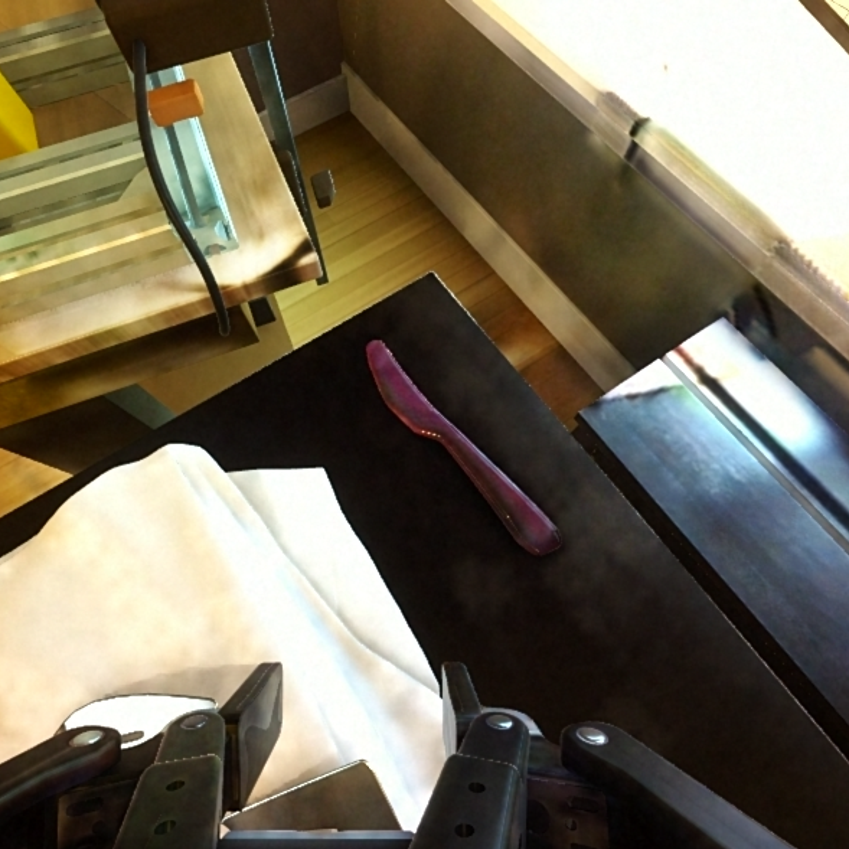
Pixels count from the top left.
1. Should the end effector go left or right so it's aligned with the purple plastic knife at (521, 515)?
Right.
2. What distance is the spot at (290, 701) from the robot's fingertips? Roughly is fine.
9 centimetres.
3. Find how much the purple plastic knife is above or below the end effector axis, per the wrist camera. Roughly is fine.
5 centimetres up.
